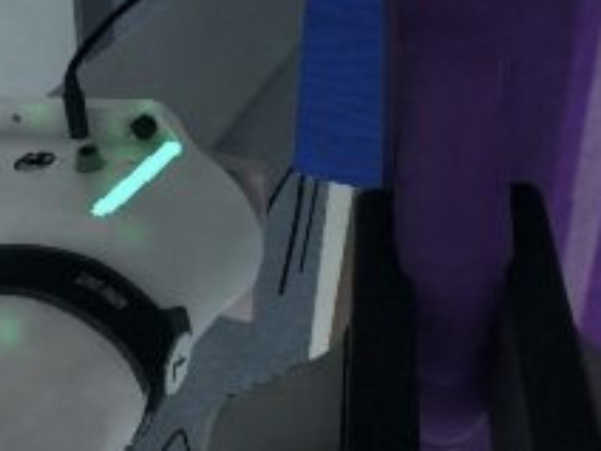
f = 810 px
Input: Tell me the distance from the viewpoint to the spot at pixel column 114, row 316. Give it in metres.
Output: 0.414 metres.
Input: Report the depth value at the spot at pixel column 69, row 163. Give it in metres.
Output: 0.494 metres.
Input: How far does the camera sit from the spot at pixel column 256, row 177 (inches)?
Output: 20.5 inches.
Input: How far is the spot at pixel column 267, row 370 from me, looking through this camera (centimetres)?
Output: 157.6 centimetres.
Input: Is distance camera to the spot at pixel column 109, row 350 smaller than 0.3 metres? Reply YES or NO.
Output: NO.
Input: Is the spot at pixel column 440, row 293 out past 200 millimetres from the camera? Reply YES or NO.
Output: NO.
